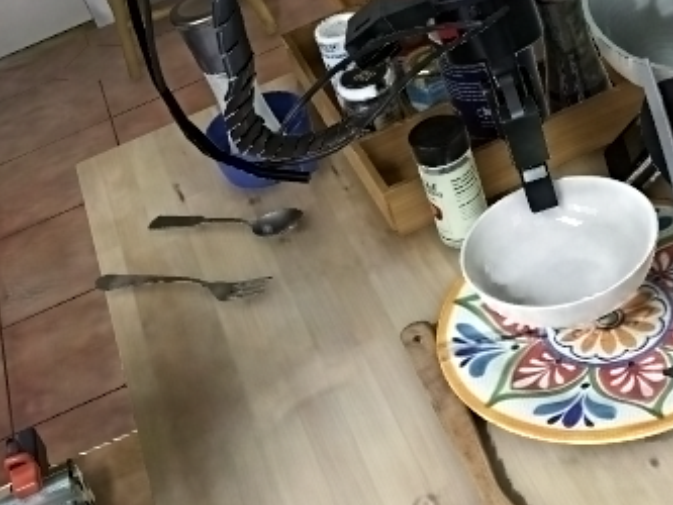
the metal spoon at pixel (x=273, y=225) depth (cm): 123.4
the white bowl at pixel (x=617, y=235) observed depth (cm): 96.4
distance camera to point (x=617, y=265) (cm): 95.1
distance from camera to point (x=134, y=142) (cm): 144.3
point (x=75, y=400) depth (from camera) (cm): 260.7
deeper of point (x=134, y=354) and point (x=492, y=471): point (x=134, y=354)
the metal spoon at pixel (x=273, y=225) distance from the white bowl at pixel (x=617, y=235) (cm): 38.1
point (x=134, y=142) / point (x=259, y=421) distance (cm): 50.7
